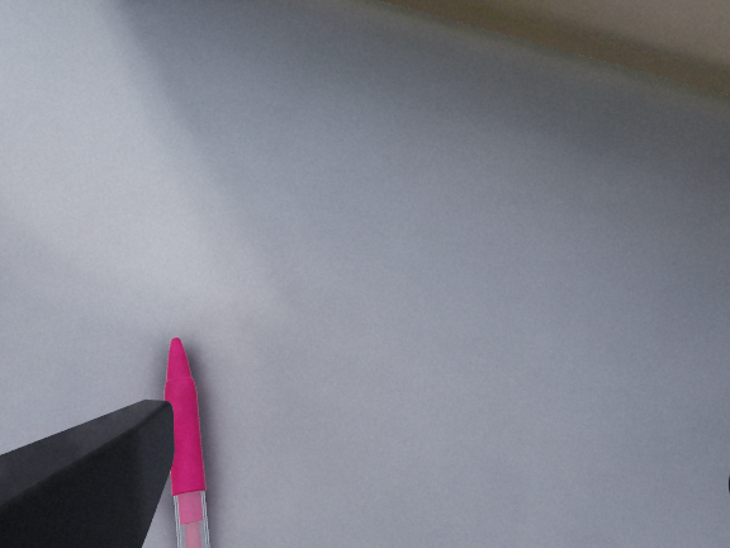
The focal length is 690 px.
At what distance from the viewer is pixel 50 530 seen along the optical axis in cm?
7.4

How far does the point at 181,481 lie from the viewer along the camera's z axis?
242 millimetres

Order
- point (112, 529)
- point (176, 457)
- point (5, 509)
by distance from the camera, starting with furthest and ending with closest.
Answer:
point (176, 457) → point (112, 529) → point (5, 509)

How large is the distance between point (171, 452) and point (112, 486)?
0.80 inches

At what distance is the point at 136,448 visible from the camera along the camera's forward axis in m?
0.091

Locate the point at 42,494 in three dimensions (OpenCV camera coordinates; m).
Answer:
(-0.033, 0.023, 0.072)

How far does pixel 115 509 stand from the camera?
0.087 meters

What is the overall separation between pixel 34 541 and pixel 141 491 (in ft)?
0.075

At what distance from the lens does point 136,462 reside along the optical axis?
92mm

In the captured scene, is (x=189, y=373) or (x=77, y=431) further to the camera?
(x=189, y=373)

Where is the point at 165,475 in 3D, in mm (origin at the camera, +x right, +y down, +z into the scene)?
(-30, 30, 104)

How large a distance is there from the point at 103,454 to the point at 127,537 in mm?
15

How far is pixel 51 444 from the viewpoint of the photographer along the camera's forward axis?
0.083m

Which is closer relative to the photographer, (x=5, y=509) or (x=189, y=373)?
(x=5, y=509)

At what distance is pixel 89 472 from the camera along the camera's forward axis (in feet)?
0.264

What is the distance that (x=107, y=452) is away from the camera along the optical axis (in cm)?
8.4
